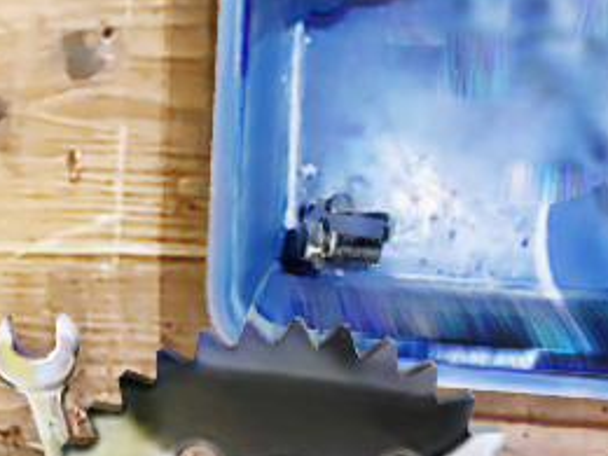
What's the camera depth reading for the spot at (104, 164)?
19 centimetres

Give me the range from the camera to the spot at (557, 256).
20 centimetres

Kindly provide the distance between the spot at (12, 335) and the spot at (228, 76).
11 centimetres

